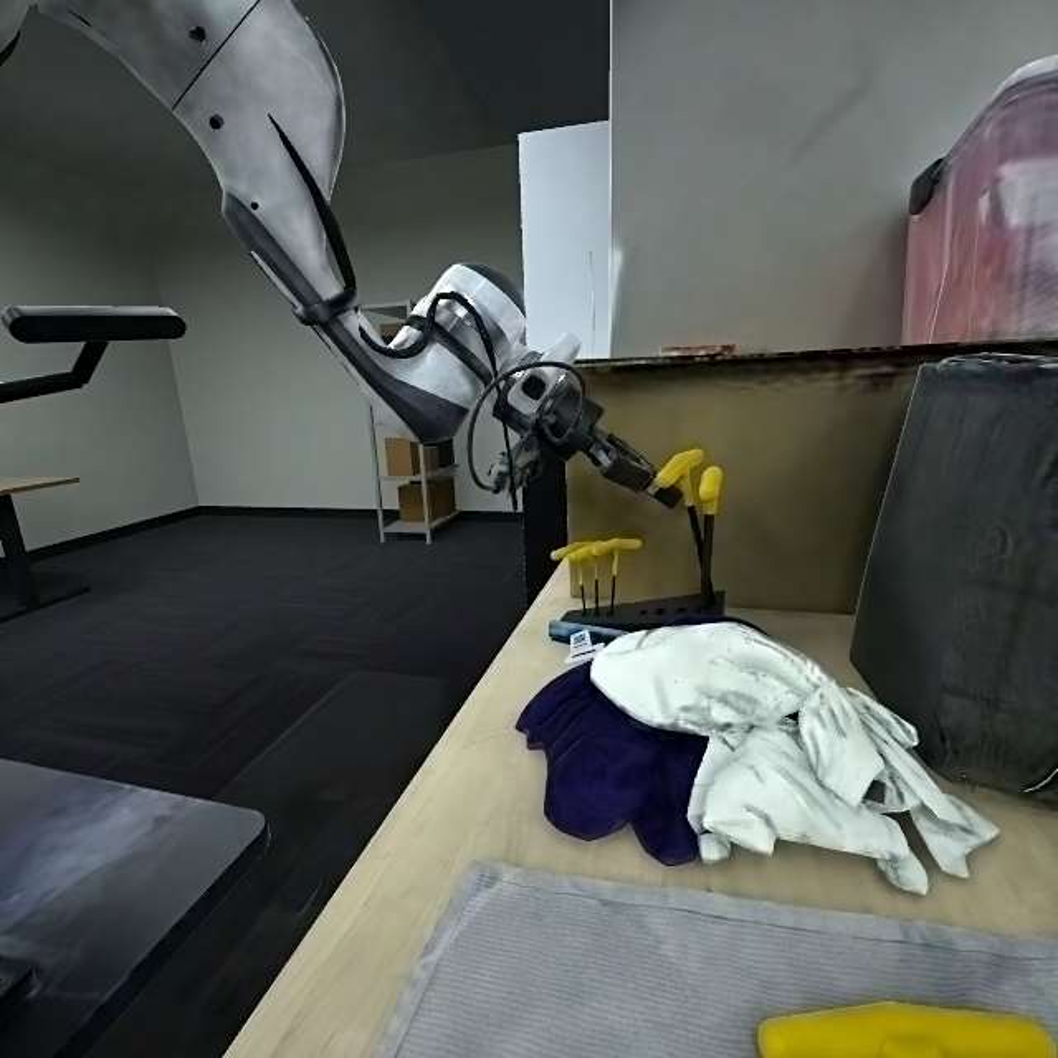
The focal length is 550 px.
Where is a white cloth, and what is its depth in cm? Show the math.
Position in the image: (824, 802)
Opposite edges: (718, 862), (836, 684)
Apparent size = √((836 − 718)² + (862 − 684)²) = 214 px
Real size ≈ 14.5 cm
Distance from the camera = focal length × real size / apparent size = 550 × 14.5 / 214 = 37.3 cm
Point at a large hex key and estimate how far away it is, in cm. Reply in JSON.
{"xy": [665, 476], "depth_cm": 56.1}
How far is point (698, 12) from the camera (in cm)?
112.2
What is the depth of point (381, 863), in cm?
36.8
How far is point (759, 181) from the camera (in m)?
1.17
